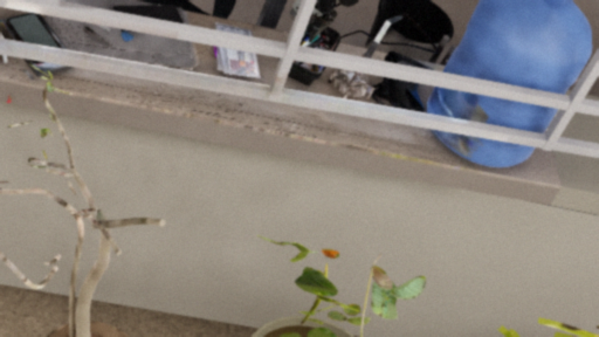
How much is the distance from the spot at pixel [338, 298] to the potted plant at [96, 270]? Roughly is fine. About 0.8 meters.
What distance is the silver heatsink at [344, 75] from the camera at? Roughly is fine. About 3.6 meters.
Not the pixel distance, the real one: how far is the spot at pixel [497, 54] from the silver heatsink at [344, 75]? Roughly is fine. About 0.4 meters.
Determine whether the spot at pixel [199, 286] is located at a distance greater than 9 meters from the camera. No.
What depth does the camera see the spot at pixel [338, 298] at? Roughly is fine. About 3.9 meters.
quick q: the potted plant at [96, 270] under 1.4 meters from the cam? No.
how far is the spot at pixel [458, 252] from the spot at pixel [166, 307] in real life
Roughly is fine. About 0.8 meters.
